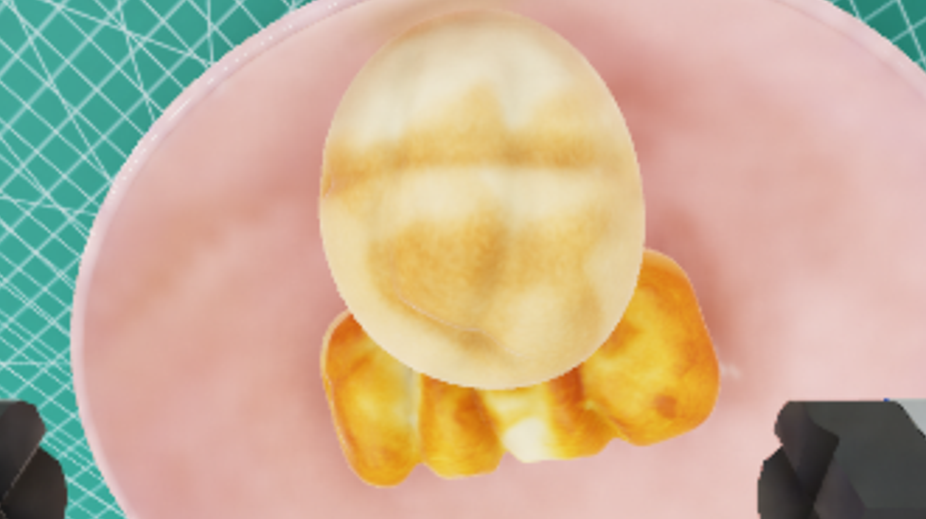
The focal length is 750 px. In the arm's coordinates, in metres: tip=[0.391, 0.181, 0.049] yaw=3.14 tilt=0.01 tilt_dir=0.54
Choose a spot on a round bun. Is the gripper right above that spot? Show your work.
Round bun: pixel (467, 248)
Spot straight below the gripper: (432, 177)
Gap right in the picture ≈ 0.007 m
Gap up in the picture ≈ -0.012 m
Picture right, in the arm's axes = (cos(yaw), sin(yaw)) = (cos(3.14), sin(3.14)) = (-1.000, 0.002)
Picture up, in the arm's axes = (-sin(yaw), cos(yaw)) = (-0.002, -1.000)
Move = gap right × picture right + gap up × picture up = 0.007 × (-1.000, 0.002) + (-0.012) × (-0.002, -1.000) = (-0.007, 0.012) m
Goal = tip + move = (0.391, 0.181) + (-0.007, 0.012) = (0.384, 0.193) m
Length of the move = √((-0.007)² + 0.012²) = 0.014 m
Lined up (within 0.02 m)? 0.014 < 0.02, so yes
